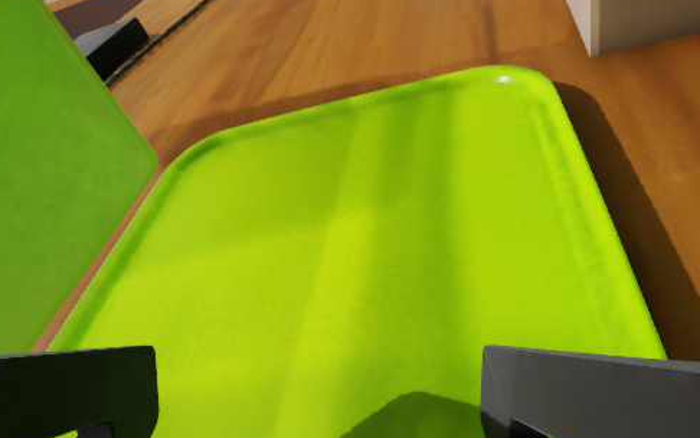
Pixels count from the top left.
Which lies at the greater depth: the point at (x=362, y=43) or the dark cable near (x=183, y=19)? -> dark cable near (x=183, y=19)
When you look at this picture and think about how far things are from the camera, which would you say is nearer, the point at (x=368, y=144) or the point at (x=195, y=35)? -> point at (x=368, y=144)
I want to know how far the point at (x=131, y=77) is from the camera. Use mm. Digits only. -> 360
Straight-line distance, the point at (x=368, y=144) to the dark cable near (x=183, y=19) in mm? Digits only. -> 350
Give the depth of the point at (x=414, y=343) relative to the camera. Use mm. Digits only. -> 101
depth of the point at (x=235, y=164)
Use mm. Digits only. -> 185
Estimate depth: the point at (x=216, y=371). Use mm. Digits only. -> 114
